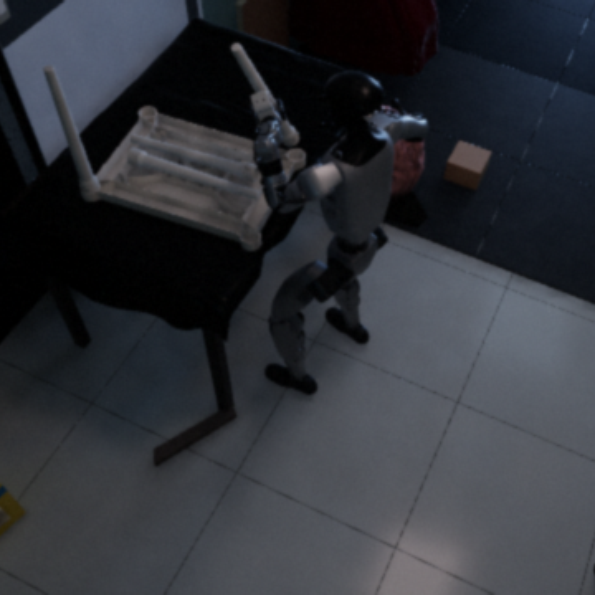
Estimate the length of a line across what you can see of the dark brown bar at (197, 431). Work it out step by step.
Actual size ~ 31.4 cm
Edge pixels: (153, 458), (234, 410)
Size in pixels = sqrt((234 - 153)**2 + (458 - 410)**2) = 94 px
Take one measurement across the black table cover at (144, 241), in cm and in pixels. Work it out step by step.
Actual size ~ 75.7 cm
Edge pixels: (14, 207), (260, 272)
Size in pixels = sqrt((260 - 14)**2 + (272 - 207)**2) = 254 px
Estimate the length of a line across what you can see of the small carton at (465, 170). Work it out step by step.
Actual size ~ 19.3 cm
Edge pixels: (460, 185), (474, 145)
Size in pixels = sqrt((474 - 460)**2 + (185 - 145)**2) = 42 px
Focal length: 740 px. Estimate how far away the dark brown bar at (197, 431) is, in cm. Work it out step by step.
Depth = focal length * actual size / size in pixels = 740 * 31.4 / 94 = 247.2 cm
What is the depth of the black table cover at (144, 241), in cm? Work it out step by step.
Depth = focal length * actual size / size in pixels = 740 * 75.7 / 254 = 220.5 cm
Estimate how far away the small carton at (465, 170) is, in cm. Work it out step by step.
Depth = focal length * actual size / size in pixels = 740 * 19.3 / 42 = 340.0 cm
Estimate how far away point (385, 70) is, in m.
3.48
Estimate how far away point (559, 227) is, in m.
3.25
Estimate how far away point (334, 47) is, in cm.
350.7
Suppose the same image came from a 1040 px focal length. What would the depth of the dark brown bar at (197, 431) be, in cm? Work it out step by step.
Depth = focal length * actual size / size in pixels = 1040 * 31.4 / 94 = 347.4 cm
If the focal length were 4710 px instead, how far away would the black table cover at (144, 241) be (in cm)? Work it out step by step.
Depth = focal length * actual size / size in pixels = 4710 * 75.7 / 254 = 1403.7 cm
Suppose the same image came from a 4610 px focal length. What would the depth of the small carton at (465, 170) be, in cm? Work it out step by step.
Depth = focal length * actual size / size in pixels = 4610 * 19.3 / 42 = 2118.4 cm
